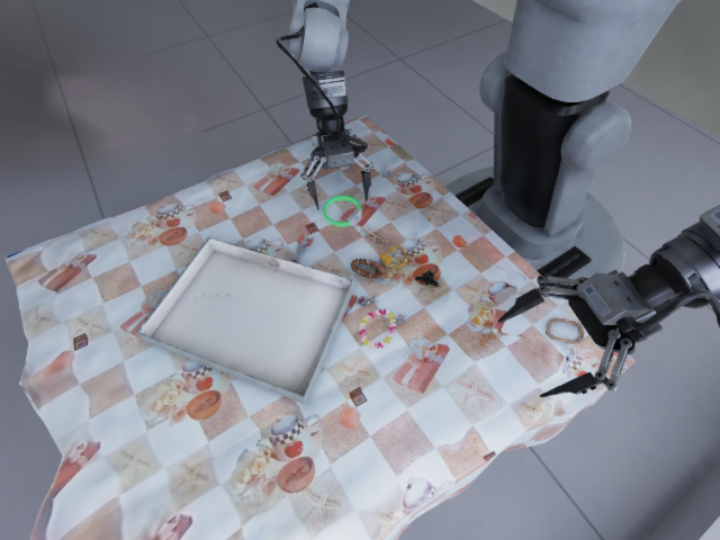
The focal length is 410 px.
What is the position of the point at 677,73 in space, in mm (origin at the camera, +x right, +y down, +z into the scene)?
(1427, -882, 1824)

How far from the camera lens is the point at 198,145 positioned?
5.821 ft

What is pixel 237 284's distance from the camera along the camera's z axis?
75.2 cm

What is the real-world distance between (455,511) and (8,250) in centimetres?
169.4

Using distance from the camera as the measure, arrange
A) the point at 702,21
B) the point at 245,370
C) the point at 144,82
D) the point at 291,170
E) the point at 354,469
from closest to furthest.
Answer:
the point at 354,469 → the point at 245,370 → the point at 291,170 → the point at 702,21 → the point at 144,82

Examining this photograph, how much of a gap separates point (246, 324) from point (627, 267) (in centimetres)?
132.6

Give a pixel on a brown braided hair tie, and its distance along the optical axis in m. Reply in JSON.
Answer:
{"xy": [569, 342], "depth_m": 0.682}

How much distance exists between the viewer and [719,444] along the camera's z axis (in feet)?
3.55

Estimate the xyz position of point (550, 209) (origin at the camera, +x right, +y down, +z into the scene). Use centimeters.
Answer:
(44.4, -14.0, 94.5)

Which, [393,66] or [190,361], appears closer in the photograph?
[190,361]

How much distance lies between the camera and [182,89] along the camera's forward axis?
2016 mm

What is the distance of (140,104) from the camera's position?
1948mm

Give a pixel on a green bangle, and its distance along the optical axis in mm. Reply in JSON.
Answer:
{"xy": [350, 222], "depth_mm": 824}

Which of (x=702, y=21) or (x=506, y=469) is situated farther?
(x=702, y=21)

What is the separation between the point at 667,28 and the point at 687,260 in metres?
2.02

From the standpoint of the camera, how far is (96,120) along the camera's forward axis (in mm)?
1875

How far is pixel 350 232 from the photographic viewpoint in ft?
2.71

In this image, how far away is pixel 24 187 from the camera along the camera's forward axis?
1632 mm

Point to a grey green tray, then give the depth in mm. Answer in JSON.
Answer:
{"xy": [291, 339], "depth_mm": 689}

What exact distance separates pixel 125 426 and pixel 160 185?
1262 mm
